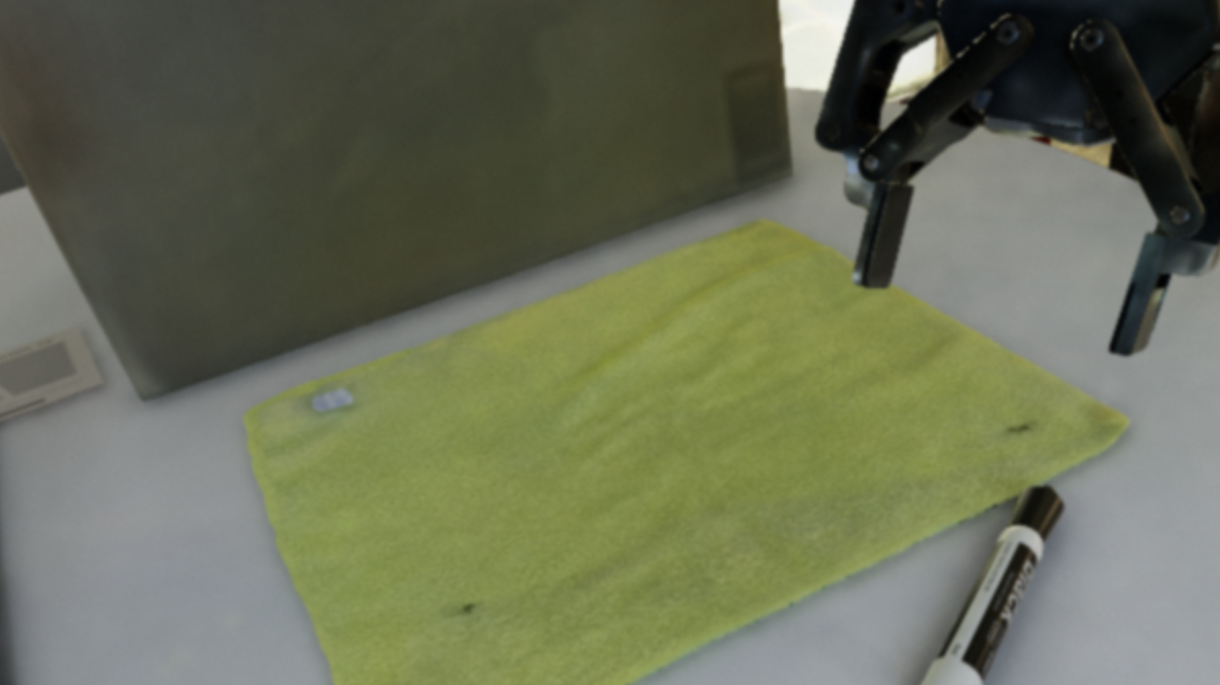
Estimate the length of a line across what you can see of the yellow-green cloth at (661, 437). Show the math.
True size ≈ 36.0 cm
Endpoints: (311, 617), (927, 302)
Size in the image = √((927 − 311)² + (617 − 302)²) = 692 px
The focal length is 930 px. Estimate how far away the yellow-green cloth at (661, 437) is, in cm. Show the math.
Distance = focal length × true size ÷ size in the image = 930 × 36.0 ÷ 692 = 48.4 cm
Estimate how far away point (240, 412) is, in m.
0.56
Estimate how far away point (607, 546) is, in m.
0.41
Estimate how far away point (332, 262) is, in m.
0.59
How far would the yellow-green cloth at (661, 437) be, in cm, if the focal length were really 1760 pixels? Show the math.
Distance = focal length × true size ÷ size in the image = 1760 × 36.0 ÷ 692 = 91.6 cm
